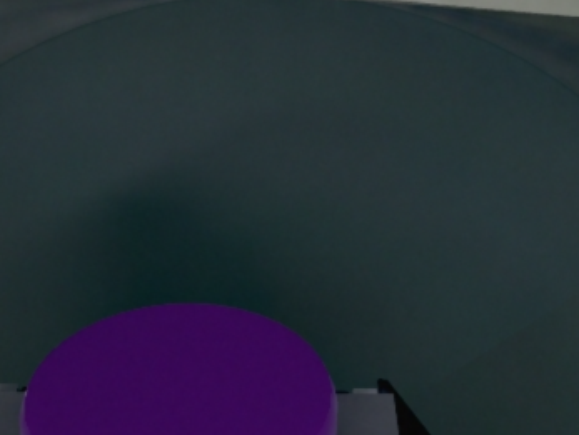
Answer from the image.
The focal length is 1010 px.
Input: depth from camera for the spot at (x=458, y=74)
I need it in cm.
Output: about 17.0 centimetres
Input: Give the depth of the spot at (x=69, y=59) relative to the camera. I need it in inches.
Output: about 6.6 inches
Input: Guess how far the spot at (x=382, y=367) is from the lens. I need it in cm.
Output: about 18.2 centimetres
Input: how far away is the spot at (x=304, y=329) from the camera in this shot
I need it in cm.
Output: about 18.0 centimetres
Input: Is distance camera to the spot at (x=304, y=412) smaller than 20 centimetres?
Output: yes
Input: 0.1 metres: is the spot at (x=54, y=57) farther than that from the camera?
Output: yes
